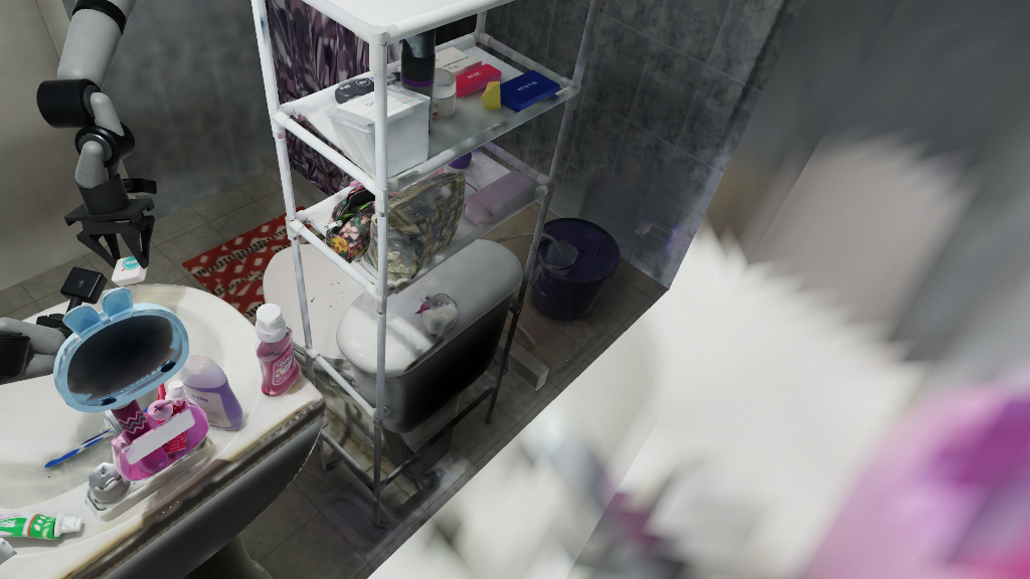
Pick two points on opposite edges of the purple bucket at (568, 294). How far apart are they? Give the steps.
Actual size ≈ 38.1 cm
Edge pixels: (560, 320), (587, 221)
Size in the image = √((587 − 560)² + (320 − 221)²) = 103 px
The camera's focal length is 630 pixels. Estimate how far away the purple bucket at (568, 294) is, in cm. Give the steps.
Depth = focal length × actual size / size in the image = 630 × 38.1 / 103 = 233.0 cm
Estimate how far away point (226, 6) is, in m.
2.135
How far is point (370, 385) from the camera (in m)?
1.291
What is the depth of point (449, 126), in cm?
101.3
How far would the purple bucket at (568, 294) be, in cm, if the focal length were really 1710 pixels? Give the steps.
Depth = focal length × actual size / size in the image = 1710 × 38.1 / 103 = 632.5 cm
